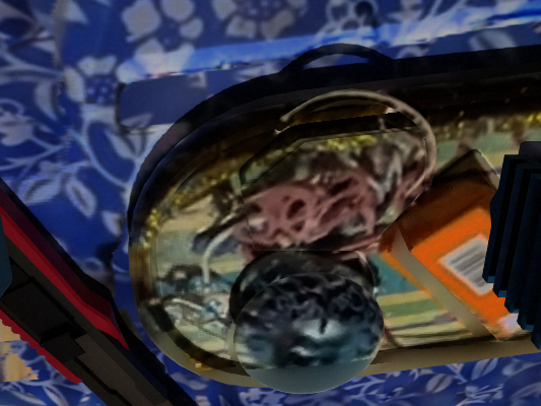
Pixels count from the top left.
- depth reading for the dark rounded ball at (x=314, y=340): 7.3 inches.
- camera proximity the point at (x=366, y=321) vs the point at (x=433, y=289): The point at (x=366, y=321).
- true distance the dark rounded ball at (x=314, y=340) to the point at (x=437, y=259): 1.9 inches.
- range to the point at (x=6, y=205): 6.8 inches.
